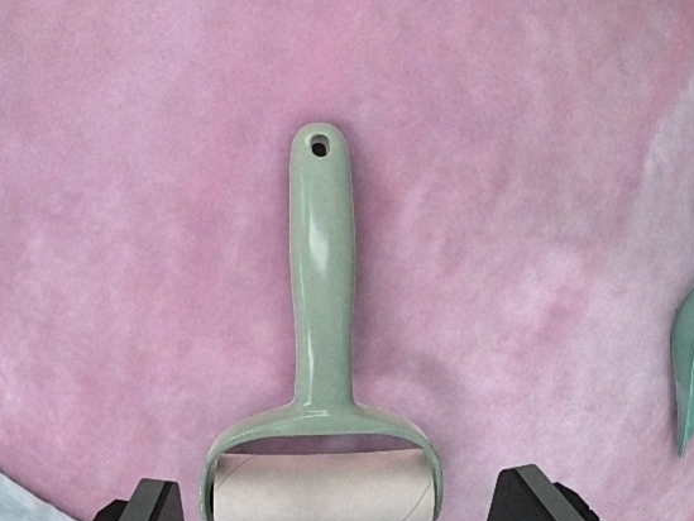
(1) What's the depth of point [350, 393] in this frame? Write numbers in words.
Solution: One hundred seventy-eight millimetres
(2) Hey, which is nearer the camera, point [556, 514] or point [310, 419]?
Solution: Point [556, 514]
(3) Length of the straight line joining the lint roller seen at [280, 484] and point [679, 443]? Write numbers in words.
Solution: Two hundred seventy-eight millimetres
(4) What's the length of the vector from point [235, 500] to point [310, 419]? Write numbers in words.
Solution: Fifty-six millimetres
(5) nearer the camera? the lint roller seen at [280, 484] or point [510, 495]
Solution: Point [510, 495]
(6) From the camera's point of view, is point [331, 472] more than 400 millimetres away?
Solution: No
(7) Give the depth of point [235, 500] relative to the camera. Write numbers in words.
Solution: One hundred eighty millimetres
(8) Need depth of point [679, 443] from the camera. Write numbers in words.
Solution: Two hundred fifty-one millimetres
